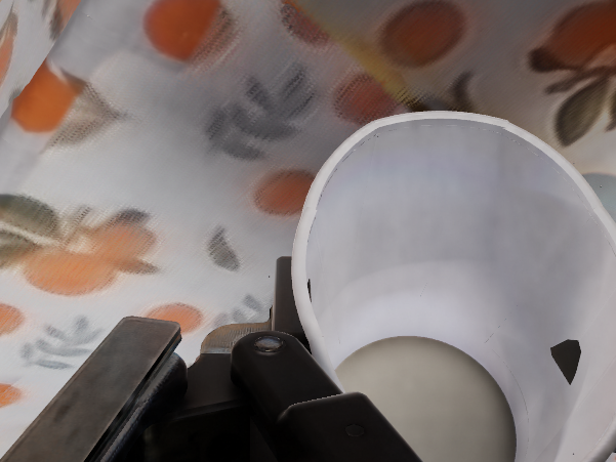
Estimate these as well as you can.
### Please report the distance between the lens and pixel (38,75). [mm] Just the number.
196

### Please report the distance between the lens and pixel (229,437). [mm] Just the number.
119

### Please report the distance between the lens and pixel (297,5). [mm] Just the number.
189

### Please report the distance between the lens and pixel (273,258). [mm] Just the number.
265

